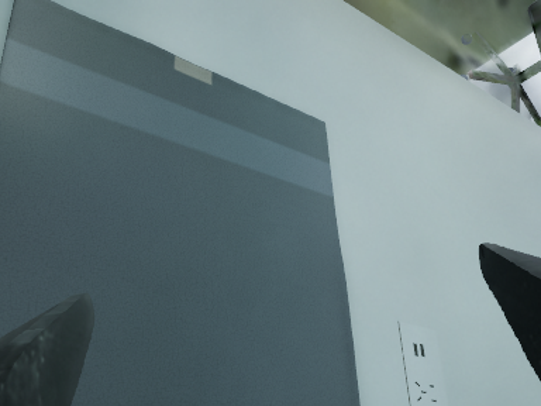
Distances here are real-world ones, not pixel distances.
How far does the spot at pixel x=212, y=133 sit from the spot at pixel x=127, y=66? No need to be exact.
Answer: About 10 cm
Can you measure the spot at pixel x=524, y=257 to the spot at pixel x=99, y=110? No need to be exact.
Answer: About 44 cm
Say which is nearer to the lens: the spot at pixel x=99, y=110 or the spot at pixel x=124, y=339.
Answer: The spot at pixel x=124, y=339
